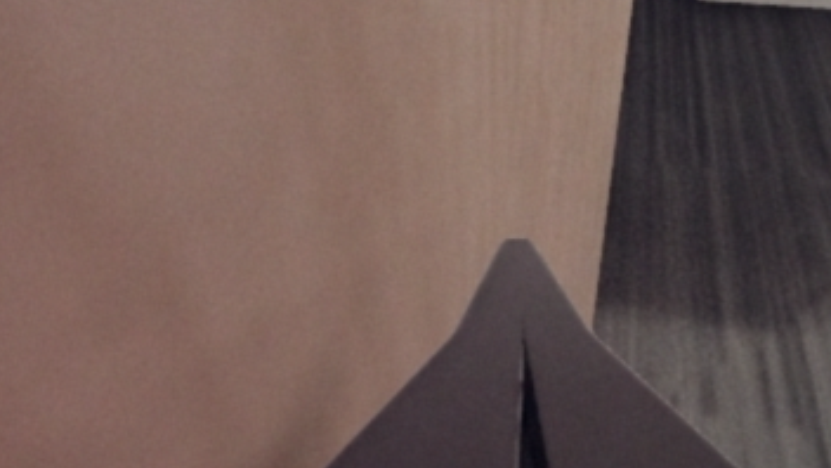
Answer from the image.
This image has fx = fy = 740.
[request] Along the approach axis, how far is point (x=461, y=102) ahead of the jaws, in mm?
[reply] 47 mm from the fingertips.
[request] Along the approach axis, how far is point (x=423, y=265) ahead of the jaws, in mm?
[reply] 28 mm from the fingertips.
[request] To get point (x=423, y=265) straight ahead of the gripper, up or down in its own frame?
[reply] It's down in the gripper's frame.
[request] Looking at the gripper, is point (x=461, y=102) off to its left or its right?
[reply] My answer: left.
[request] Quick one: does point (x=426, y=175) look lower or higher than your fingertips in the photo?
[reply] Point (x=426, y=175) is higher in the photo.
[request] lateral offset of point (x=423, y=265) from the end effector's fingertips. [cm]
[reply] Should be 1.8 cm to the left.
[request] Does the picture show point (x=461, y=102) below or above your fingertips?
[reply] Point (x=461, y=102) appears above the fingertips in the picture.
